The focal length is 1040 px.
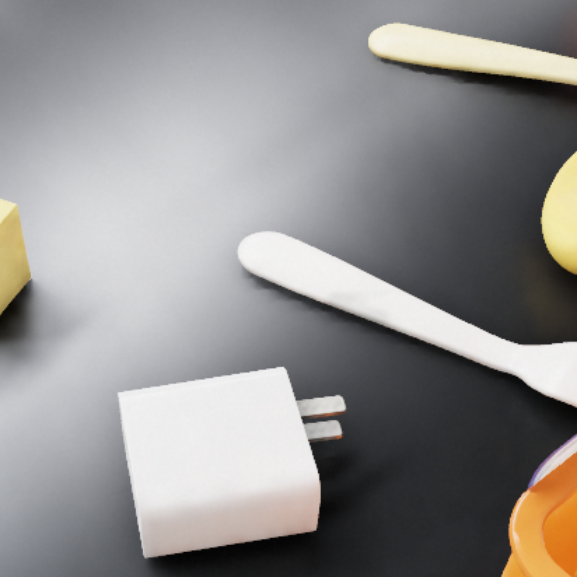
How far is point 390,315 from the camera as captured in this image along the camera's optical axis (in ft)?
1.167

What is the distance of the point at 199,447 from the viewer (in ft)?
0.945

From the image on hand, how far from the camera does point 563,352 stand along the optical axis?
1.120 ft

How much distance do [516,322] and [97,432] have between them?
0.144 m

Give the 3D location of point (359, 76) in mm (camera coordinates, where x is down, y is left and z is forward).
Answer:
(-87, -28, 452)

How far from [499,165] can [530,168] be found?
1.1 centimetres

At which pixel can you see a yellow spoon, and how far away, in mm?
(419,41), 458 mm

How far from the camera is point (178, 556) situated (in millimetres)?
296

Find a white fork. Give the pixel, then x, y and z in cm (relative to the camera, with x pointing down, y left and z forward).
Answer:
(286,256), at (-1.1, 0.2, 37.1)

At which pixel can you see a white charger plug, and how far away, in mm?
[199,482], 280 mm

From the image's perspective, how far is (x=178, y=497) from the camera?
0.277 meters

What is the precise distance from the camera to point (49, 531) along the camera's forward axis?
0.980ft

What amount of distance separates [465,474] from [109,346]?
0.121 meters

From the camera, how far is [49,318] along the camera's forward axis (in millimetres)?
355

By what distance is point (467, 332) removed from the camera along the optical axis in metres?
0.352

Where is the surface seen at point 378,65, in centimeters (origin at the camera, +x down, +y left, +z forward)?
(-9.2, -3.6, 45.8)
